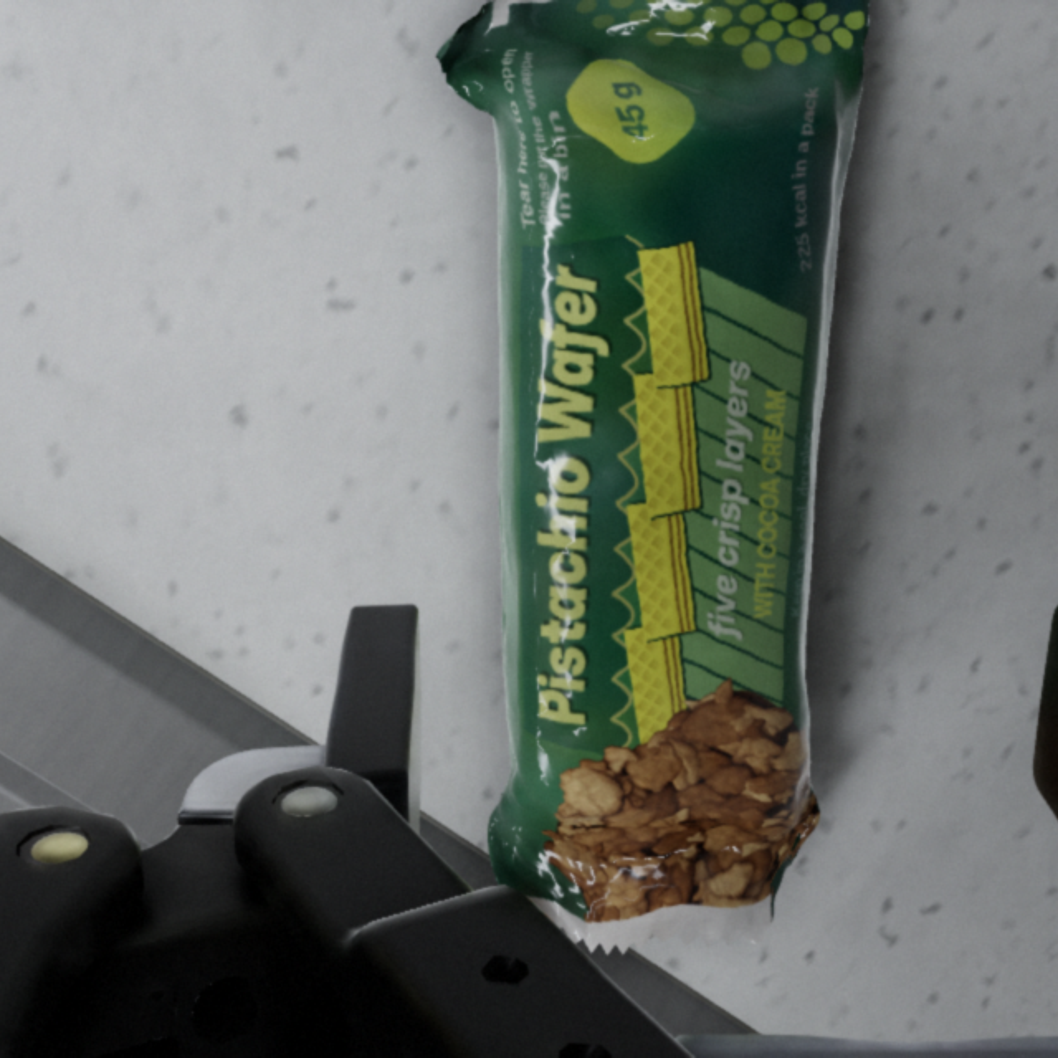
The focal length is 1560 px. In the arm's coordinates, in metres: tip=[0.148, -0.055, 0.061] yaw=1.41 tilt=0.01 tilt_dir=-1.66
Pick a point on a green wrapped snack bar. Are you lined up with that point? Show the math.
Green wrapped snack bar: pixel (667, 407)
Going straight down, the gripper lands at: (682, 561)
Offset right in the image ≈ -0.002 m
Offset up in the image ≈ 0.020 m
Image right, in the arm's axes = (cos(yaw), sin(yaw)) = (cos(1.41), sin(1.41)) = (0.160, 0.987)
Image up, in the arm's axes = (-sin(yaw), cos(yaw)) = (-0.987, 0.160)
Move = offset right * image right + offset up * image up = -0.002 * (0.160, 0.987) + 0.020 * (-0.987, 0.160) = (-0.020, 0.001) m
Target = tip + move = (0.148, -0.055) + (-0.020, 0.001) = (0.128, -0.054) m
Distance to move = sqrt((-0.020)^2 + 0.001^2) = 0.02002 m
Lined up (within 0.02 m)? 0.02002 >= 0.02, so no
